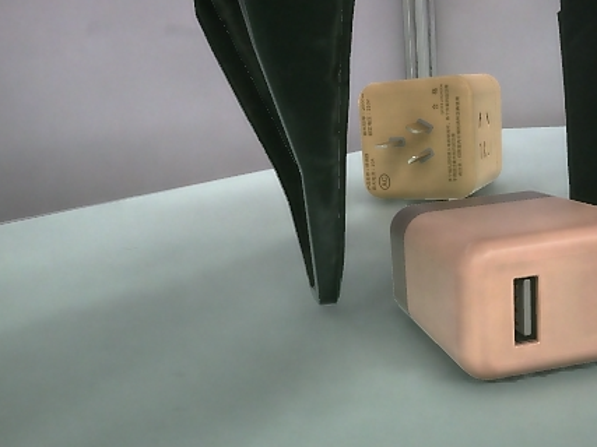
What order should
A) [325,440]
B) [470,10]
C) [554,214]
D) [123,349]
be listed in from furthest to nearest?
[470,10], [123,349], [554,214], [325,440]

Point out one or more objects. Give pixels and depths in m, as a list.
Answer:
- yellow plug adapter (403, 122): 0.296 m
- pink small plug adapter (501, 317): 0.107 m

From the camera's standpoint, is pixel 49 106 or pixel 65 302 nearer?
pixel 65 302

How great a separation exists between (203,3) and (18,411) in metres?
0.097

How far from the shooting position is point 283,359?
0.132 metres

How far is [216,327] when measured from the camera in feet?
0.511

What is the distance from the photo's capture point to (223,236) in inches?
10.38

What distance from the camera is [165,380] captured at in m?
0.128

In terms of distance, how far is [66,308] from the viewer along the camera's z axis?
7.29 inches

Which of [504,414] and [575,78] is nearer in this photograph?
[504,414]

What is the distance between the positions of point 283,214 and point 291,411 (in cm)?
19.6

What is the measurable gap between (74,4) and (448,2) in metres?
0.459

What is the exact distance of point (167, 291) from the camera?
0.192 metres

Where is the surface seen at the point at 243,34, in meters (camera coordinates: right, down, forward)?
(-0.011, -0.038, 0.129)

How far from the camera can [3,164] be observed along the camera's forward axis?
0.415m

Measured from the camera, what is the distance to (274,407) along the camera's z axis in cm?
11.2

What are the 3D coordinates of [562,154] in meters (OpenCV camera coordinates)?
(0.185, -0.048, 0.429)
